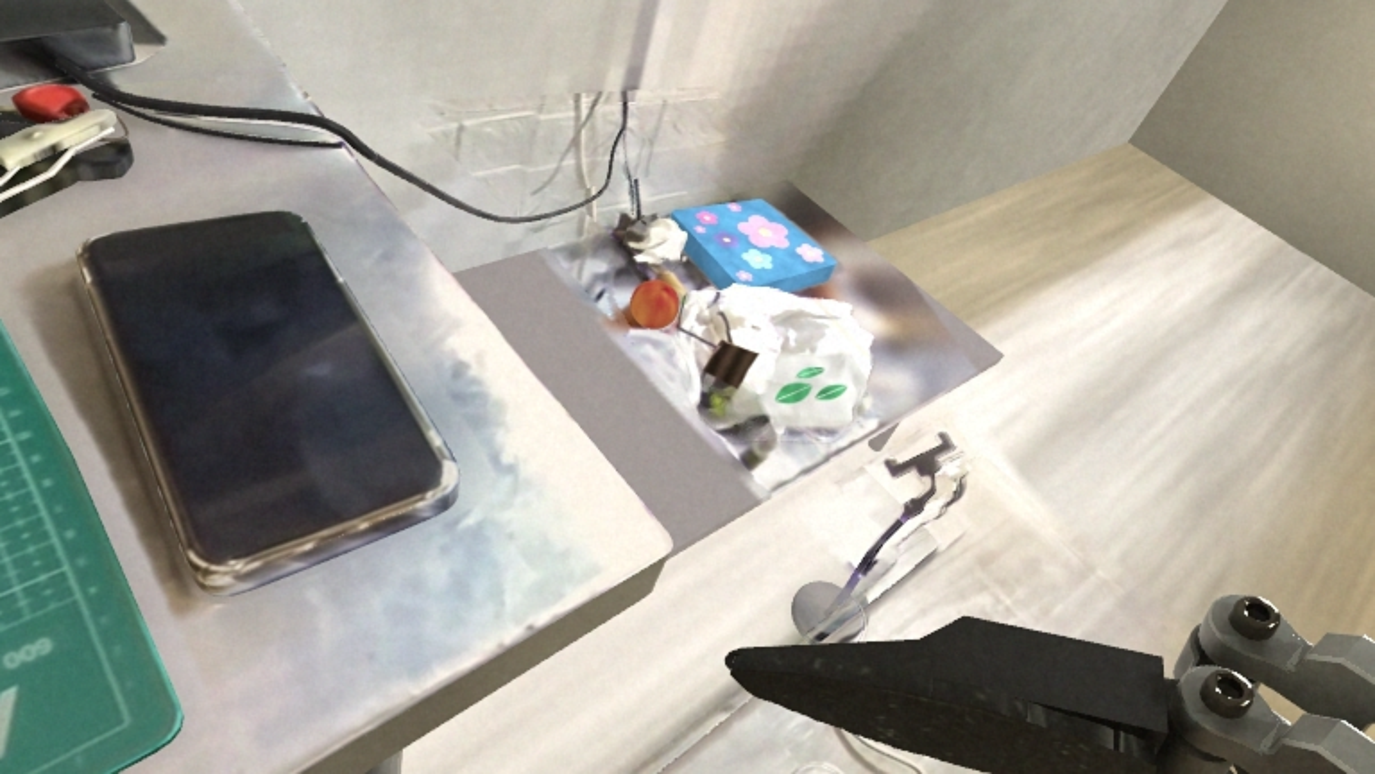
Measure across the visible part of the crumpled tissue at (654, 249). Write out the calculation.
Physical span ≈ 8.6 cm
Opposite edges: (625, 235), (678, 261)
Span in pixels = √((678 − 625)² + (261 − 235)²) = 59 px
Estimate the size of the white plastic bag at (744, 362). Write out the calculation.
Physical span ≈ 27.2 cm
Opposite edges: (673, 362), (873, 362)
Span in pixels = 873 − 673 = 200 px
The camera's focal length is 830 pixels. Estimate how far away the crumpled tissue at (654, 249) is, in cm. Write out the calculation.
Depth = focal length × physical span ÷ span in pixels = 830 × 8.6 ÷ 59 = 121.0 cm
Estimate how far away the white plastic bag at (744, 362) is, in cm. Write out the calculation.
Depth = focal length × physical span ÷ span in pixels = 830 × 27.2 ÷ 200 = 112.9 cm
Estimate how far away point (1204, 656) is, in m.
0.12
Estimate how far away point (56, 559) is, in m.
0.23
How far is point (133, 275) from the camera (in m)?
0.30
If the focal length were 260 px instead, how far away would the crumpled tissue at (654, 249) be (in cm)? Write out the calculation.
Depth = focal length × physical span ÷ span in pixels = 260 × 8.6 ÷ 59 = 37.9 cm
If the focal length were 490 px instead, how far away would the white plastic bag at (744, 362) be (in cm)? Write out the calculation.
Depth = focal length × physical span ÷ span in pixels = 490 × 27.2 ÷ 200 = 66.6 cm
